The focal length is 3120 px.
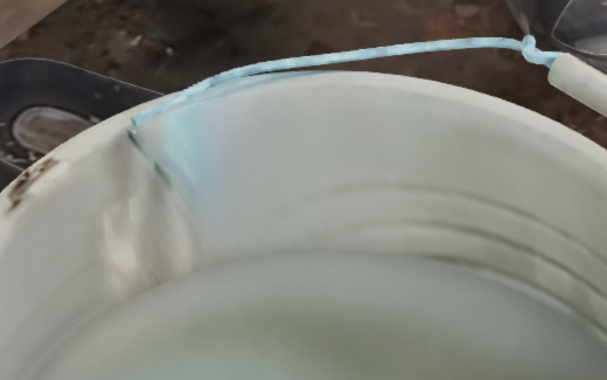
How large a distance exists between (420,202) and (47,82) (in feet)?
1.026

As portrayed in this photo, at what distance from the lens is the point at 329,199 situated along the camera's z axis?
52.09 inches

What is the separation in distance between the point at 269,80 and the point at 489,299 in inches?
5.37

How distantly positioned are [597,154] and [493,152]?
48 mm

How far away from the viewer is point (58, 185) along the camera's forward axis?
49.04 inches

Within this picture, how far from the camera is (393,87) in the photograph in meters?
1.282

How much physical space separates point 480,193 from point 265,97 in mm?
101

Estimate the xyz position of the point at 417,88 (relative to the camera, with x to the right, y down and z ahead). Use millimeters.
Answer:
(47, -42, 1282)

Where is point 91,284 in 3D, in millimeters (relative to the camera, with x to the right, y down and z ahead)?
(-88, 39, 1299)

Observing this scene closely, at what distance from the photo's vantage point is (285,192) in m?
1.318

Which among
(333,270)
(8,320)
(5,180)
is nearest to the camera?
(8,320)

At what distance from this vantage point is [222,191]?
4.294 ft

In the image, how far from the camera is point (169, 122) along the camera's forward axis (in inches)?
49.96

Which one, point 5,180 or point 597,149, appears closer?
point 597,149

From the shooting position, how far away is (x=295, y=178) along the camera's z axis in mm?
1314

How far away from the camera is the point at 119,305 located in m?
1.319

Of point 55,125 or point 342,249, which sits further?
point 55,125
